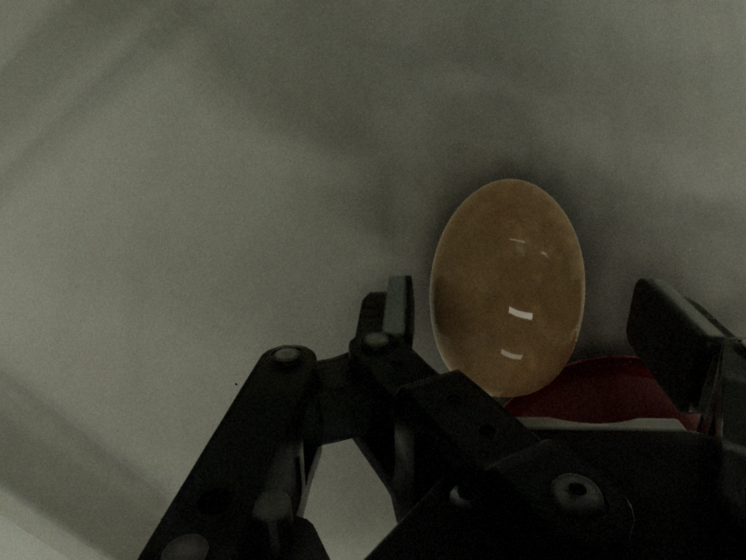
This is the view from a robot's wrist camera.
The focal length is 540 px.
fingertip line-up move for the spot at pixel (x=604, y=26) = 2.0 centimetres to the right, 7.7 centimetres up
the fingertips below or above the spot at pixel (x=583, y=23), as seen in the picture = below
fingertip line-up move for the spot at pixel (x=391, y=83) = 3.9 centimetres to the left, 6.2 centimetres up
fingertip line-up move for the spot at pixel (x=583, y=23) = 1.4 centimetres to the right, 7.7 centimetres up
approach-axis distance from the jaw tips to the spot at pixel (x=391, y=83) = 1.2 centimetres
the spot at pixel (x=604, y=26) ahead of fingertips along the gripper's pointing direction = 1.3 centimetres
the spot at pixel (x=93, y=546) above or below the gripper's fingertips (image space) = below
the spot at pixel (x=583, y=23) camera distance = 15.0 centimetres
